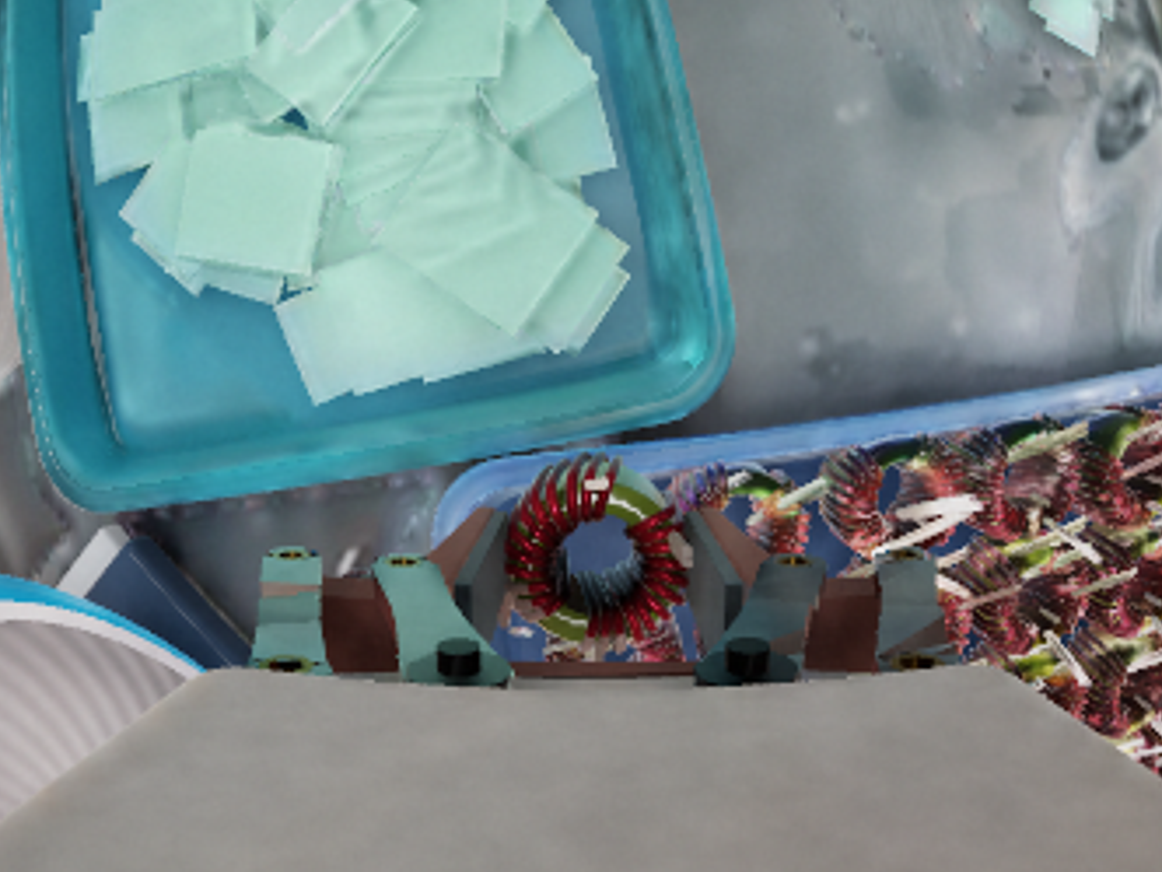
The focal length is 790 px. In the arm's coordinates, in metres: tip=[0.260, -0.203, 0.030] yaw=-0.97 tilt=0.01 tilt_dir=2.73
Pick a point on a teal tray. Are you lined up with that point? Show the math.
Teal tray: pixel (148, 351)
Spot straight below the gripper: (597, 486)
Error right in the picture ≈ -0.169 m
Error up in the picture ≈ 0.043 m
Picture right, in the arm's axes = (cos(yaw), sin(yaw)) = (cos(-0.97), sin(-0.97)) = (0.565, -0.825)
Picture up, in the arm's axes = (-sin(yaw), cos(yaw)) = (0.825, 0.565)
Move = error right · picture right + error up · picture up = -0.169 · (0.565, -0.825) + 0.043 · (0.825, 0.565) = (-0.060, 0.164) m
Goal = tip + move = (0.260, -0.203) + (-0.060, 0.164) = (0.200, -0.039) m
Length of the move = √((-0.060)² + 0.164²) = 0.175 m
Lined up (within 0.02 m)? 0.175 ≥ 0.02, so no
